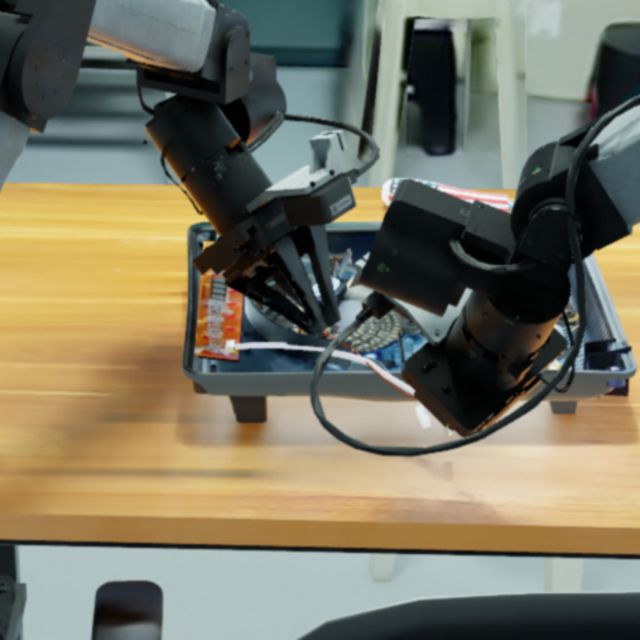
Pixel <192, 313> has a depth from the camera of 1.58 metres.
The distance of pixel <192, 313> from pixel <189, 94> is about 0.18 metres.
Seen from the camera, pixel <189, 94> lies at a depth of 1.51 metres.
